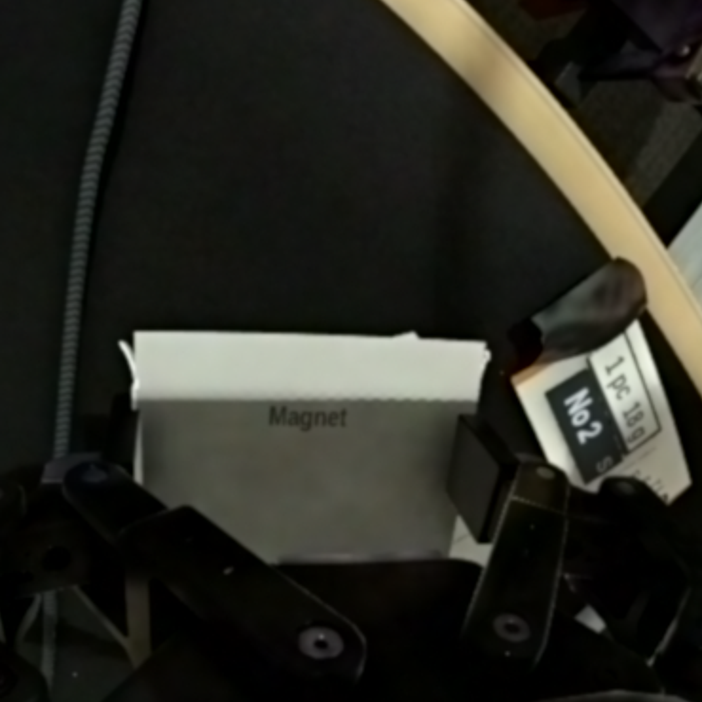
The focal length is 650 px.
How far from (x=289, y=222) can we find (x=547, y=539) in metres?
0.13

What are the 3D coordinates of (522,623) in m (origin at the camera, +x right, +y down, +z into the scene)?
(0.025, 0.036, 0.082)

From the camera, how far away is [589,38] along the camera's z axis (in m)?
0.28

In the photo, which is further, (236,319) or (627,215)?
(627,215)

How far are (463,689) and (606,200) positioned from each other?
200 mm

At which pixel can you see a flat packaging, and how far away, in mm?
(608, 393), 245 mm

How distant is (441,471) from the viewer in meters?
0.17

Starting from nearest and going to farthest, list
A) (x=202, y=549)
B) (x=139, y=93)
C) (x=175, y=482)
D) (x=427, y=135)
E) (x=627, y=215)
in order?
(x=202, y=549), (x=175, y=482), (x=139, y=93), (x=427, y=135), (x=627, y=215)

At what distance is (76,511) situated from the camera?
0.348 feet

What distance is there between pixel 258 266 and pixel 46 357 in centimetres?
7.4

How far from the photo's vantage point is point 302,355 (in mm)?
149

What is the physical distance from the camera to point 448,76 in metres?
0.20

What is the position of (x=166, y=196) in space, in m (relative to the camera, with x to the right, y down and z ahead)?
(-0.054, -0.047, 0.186)

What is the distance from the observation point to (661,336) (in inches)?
9.95

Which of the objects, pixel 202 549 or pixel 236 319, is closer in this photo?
pixel 202 549

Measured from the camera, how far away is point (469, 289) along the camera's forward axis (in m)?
0.22

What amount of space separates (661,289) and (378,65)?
14.5 cm

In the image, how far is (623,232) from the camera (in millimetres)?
236
